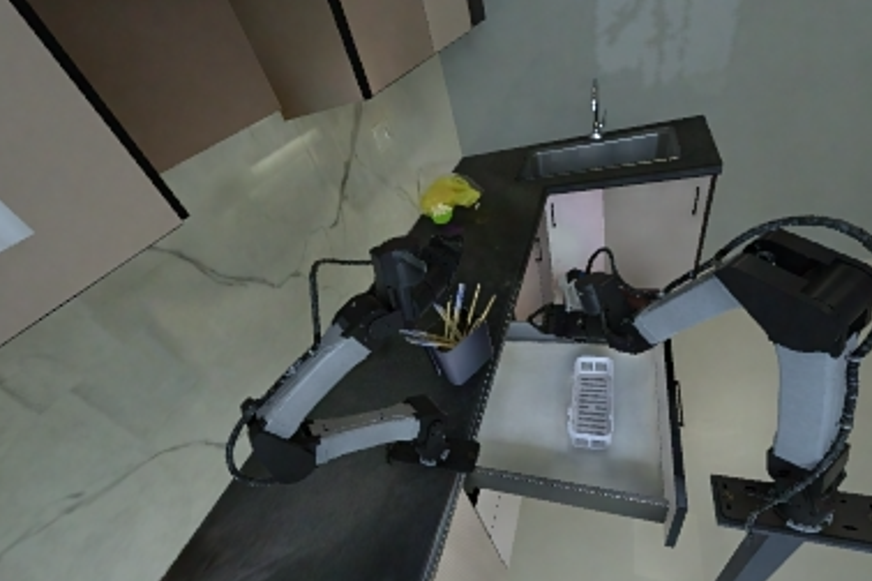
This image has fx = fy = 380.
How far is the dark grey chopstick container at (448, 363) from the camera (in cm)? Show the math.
Real size ≈ 16.6 cm
Edge pixels: (434, 371), (488, 335)
Apparent size = sqrt((488 - 434)^2 + (371 - 335)^2) = 65 px
Distance from the camera = focal length * real size / apparent size = 380 * 16.6 / 65 = 97.0 cm
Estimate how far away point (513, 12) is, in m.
1.72
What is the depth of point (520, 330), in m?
1.28
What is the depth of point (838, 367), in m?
0.41
